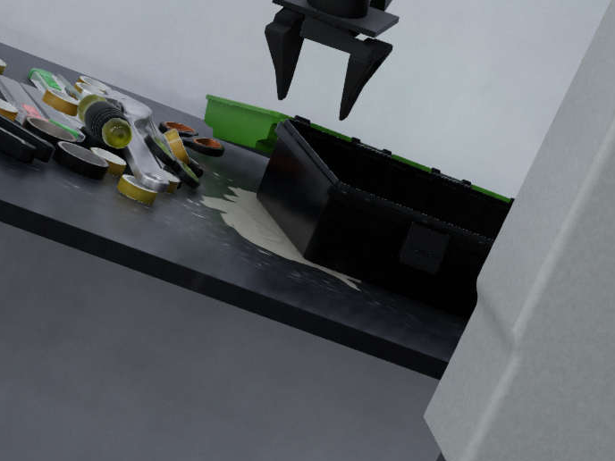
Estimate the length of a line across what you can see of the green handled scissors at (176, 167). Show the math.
True size ≈ 6.6 cm
Edge pixels: (150, 133), (193, 189)
Size in the image = sqrt((193 - 150)^2 + (189 - 133)^2) = 71 px
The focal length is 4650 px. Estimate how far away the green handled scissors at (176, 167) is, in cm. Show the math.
Depth = focal length * true size / size in the image = 4650 * 6.6 / 71 = 432.3 cm
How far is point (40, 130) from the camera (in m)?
4.137
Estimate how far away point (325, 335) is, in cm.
402.5
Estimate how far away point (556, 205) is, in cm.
374.0
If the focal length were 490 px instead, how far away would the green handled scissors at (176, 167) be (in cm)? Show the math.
Depth = focal length * true size / size in the image = 490 * 6.6 / 71 = 45.5 cm
